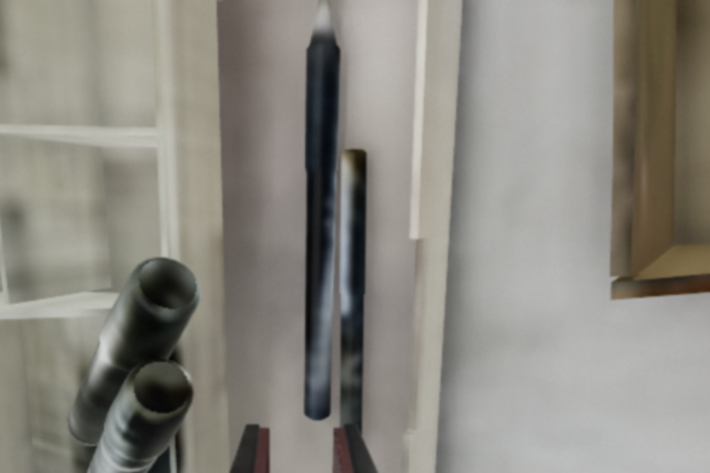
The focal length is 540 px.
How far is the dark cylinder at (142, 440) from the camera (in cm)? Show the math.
Actual size ≈ 1.7 cm
Opposite edges: (105, 420), (163, 451)
Size in the image = √((163 − 105)² + (451 − 420)²) = 66 px
Depth = focal length × actual size ÷ size in the image = 540 × 1.7 ÷ 66 = 13.9 cm
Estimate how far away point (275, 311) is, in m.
0.201
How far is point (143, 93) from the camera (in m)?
0.172
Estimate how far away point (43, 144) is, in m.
0.166
